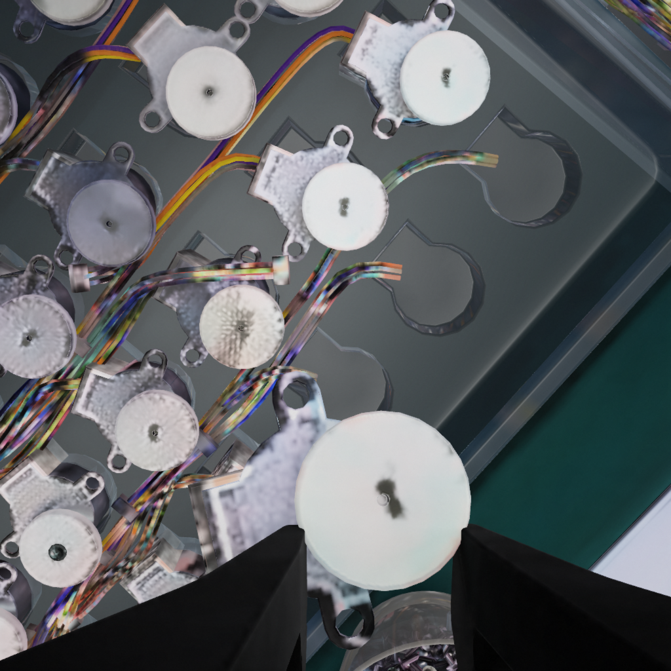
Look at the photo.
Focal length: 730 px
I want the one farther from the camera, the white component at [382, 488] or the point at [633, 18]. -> the point at [633, 18]
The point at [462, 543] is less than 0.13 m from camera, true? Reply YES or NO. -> YES
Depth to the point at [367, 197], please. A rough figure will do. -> roughly 0.18 m
